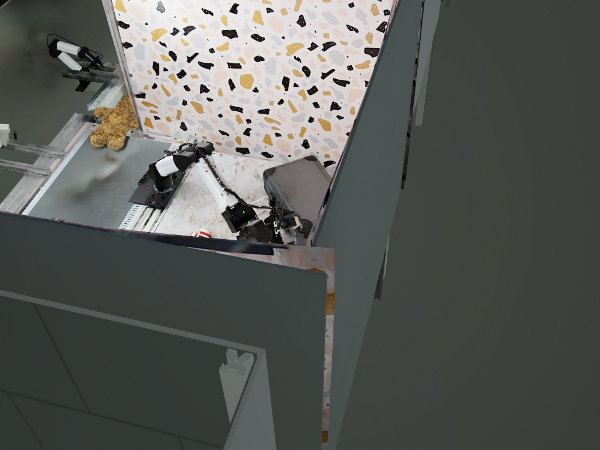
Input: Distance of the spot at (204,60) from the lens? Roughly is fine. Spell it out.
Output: Two hundred forty-one centimetres
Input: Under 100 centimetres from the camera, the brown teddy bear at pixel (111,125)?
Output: Nope
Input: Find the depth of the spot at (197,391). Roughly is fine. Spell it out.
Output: One hundred one centimetres
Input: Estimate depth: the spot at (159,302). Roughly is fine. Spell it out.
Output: One hundred ten centimetres
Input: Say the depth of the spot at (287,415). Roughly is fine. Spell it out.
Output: One hundred twenty-seven centimetres
